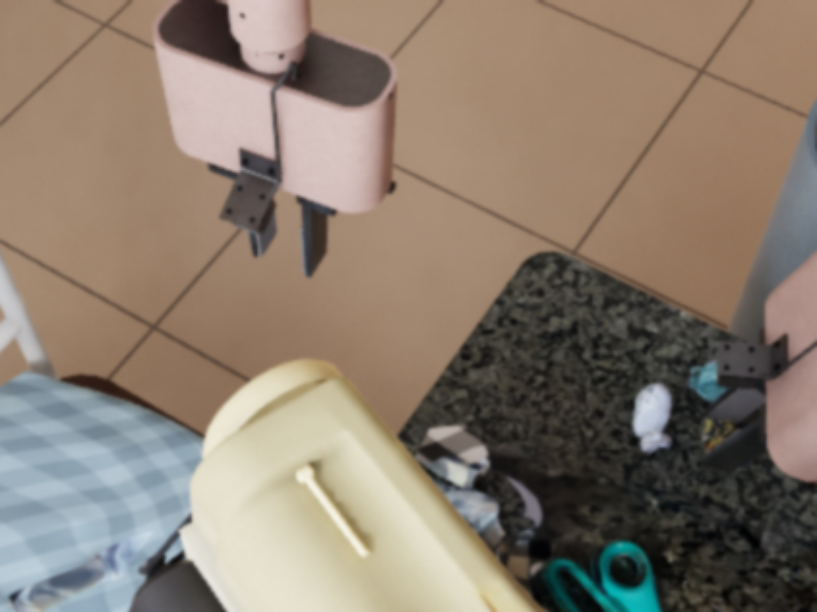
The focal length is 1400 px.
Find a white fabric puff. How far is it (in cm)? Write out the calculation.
Position in the image: (647, 405)
Endpoints: (652, 383), (652, 451)
Size in pixels = 451 - 383 = 68 px
Real size: about 5.2 cm
Distance from the camera = focal length * real size / size in pixels = 1400 * 5.2 / 68 = 107.1 cm
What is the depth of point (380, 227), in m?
2.138
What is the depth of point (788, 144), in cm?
223.6
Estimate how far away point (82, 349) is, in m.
2.013
